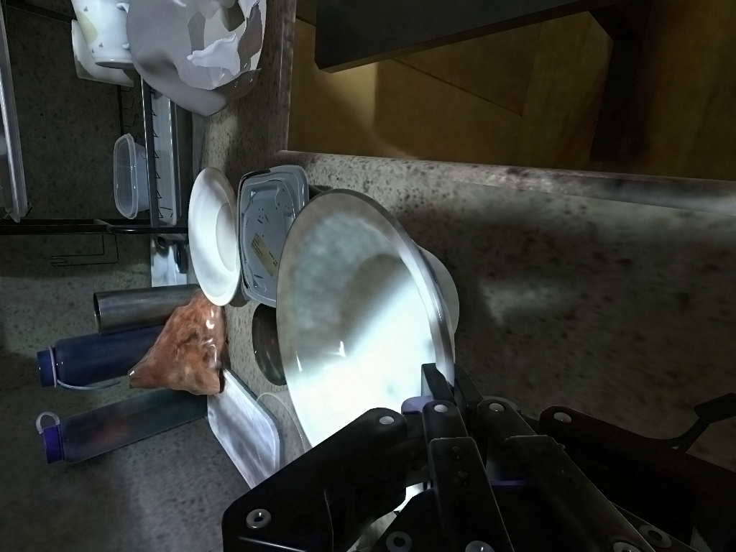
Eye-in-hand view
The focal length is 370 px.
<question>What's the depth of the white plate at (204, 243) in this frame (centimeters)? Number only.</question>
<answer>68.1</answer>
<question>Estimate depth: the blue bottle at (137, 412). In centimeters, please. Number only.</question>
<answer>73.0</answer>
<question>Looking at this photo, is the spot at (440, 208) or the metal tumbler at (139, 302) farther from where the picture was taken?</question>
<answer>metal tumbler at (139, 302)</answer>
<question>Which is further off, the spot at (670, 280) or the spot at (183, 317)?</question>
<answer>spot at (183, 317)</answer>
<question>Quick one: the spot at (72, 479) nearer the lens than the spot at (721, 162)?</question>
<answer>yes</answer>
